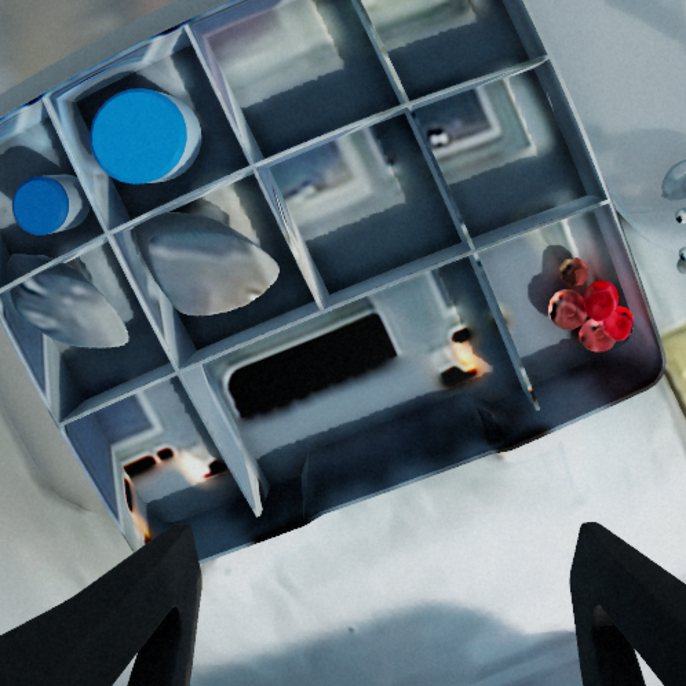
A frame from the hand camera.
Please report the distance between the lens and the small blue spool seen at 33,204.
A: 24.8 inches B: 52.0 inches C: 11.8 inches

C

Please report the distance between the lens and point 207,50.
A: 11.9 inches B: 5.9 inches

A

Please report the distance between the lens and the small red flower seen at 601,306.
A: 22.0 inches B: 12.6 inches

B

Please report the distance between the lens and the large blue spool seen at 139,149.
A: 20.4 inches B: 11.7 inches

B

